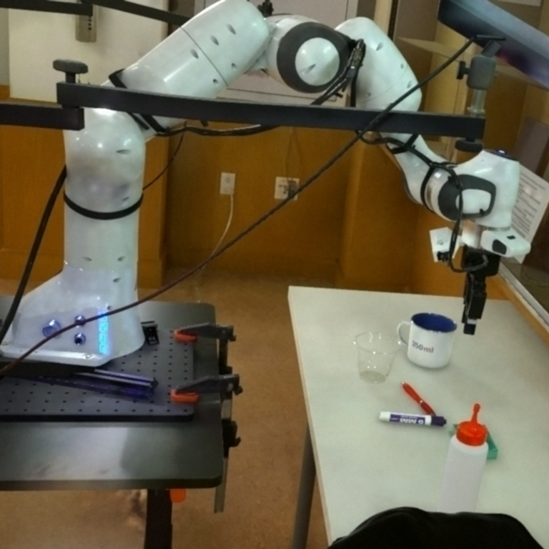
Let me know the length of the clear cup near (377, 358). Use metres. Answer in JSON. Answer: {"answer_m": 0.11}
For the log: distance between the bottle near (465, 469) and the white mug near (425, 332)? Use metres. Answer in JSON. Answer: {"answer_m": 0.56}
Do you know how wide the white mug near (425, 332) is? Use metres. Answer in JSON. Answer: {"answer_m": 0.13}
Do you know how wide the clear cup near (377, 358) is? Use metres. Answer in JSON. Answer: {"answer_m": 0.07}
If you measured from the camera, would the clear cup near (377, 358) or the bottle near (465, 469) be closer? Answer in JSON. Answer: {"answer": "bottle"}
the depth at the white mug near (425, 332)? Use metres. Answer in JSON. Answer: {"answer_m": 1.62}
